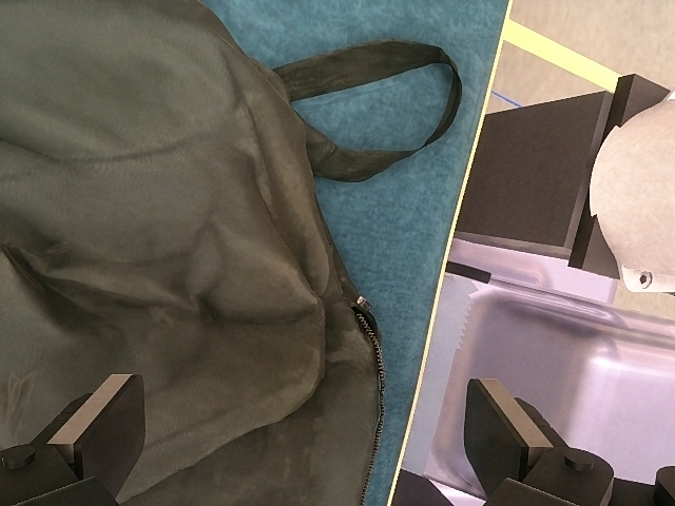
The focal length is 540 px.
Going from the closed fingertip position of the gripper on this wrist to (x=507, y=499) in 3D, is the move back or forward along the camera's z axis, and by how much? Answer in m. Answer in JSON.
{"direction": "back", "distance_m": 0.069}

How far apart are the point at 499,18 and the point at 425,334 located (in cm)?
25.4

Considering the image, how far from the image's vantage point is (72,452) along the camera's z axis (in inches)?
4.04

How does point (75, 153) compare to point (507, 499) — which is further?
point (75, 153)

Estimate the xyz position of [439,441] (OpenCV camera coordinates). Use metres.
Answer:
(0.119, 0.220, 0.627)

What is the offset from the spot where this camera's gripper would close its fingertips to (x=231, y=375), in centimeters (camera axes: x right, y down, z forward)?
(-5.0, 2.6, 14.4)

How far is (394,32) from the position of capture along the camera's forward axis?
389mm

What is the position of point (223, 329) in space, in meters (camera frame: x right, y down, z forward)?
(-0.066, 0.044, 0.309)

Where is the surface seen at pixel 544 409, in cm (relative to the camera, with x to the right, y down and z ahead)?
(19.2, 14.5, 49.7)

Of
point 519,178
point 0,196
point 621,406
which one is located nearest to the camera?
point 0,196

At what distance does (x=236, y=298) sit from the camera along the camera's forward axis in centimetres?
30.7

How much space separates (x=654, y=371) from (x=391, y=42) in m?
0.37

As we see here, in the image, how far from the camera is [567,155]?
48.8cm

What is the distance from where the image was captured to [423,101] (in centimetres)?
40.3

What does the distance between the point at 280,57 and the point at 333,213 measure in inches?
4.45

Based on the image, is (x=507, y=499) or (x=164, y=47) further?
(x=164, y=47)

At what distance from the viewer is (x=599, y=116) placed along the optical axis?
0.47 meters

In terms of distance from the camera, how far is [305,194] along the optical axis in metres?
0.32

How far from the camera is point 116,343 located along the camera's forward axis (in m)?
0.29

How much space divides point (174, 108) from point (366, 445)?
0.746ft

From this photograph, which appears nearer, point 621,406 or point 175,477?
point 175,477

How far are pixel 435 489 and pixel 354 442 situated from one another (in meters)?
0.51

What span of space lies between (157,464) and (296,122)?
0.671ft

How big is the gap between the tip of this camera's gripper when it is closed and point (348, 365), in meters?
0.19

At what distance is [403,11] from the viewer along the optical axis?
0.39m

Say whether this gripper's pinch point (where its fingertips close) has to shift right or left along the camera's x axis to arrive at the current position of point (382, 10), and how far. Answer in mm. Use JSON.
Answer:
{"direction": "right", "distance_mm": 40}

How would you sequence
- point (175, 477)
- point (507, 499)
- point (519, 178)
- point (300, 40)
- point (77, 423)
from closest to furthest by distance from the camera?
point (507, 499) < point (77, 423) < point (175, 477) < point (300, 40) < point (519, 178)
